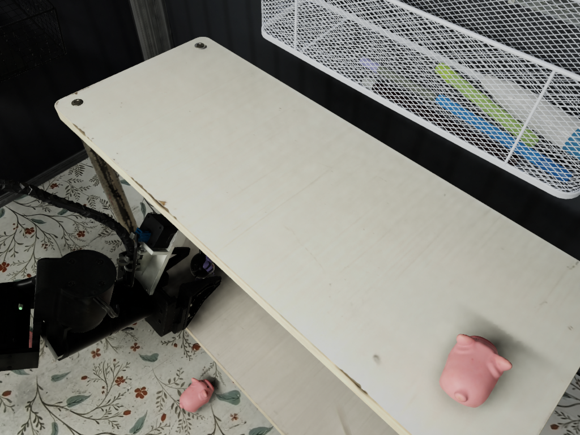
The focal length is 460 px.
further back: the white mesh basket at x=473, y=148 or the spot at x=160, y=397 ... spot at x=160, y=397
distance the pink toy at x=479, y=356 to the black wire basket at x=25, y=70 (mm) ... 685
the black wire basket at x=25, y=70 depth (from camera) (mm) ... 659
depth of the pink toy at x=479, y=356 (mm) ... 279
